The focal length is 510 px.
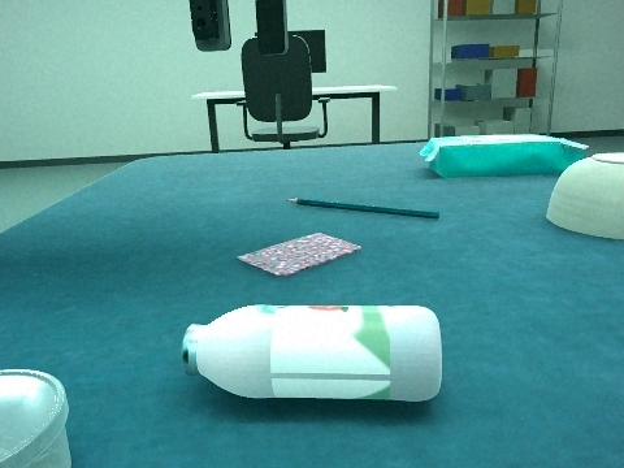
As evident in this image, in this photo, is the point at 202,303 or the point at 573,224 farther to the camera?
the point at 573,224

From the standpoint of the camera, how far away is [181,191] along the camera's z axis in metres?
0.647

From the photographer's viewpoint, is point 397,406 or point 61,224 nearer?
point 397,406

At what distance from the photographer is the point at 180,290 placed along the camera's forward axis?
347 millimetres

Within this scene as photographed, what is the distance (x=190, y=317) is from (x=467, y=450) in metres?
0.178

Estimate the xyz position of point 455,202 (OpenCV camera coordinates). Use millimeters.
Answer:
(152, -34, 538)

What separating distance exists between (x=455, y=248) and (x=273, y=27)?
8.51 inches

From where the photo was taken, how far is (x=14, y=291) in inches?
14.11

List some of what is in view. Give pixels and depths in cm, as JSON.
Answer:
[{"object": "pencil", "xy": [433, 215], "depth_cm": 47.8}, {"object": "pink patterned rectangle", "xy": [268, 256], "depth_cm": 39.6}]

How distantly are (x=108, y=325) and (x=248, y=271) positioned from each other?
0.107 metres

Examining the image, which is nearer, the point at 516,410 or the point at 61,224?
the point at 516,410

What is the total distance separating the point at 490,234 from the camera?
43.0 centimetres

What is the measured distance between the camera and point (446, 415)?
0.210 m

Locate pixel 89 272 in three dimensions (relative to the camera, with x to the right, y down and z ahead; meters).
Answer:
(-0.168, 0.029, 0.388)

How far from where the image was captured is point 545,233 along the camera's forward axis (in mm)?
427

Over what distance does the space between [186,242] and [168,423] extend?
0.816 feet

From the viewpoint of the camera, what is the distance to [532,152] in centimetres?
63.3

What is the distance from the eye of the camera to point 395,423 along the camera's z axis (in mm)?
207
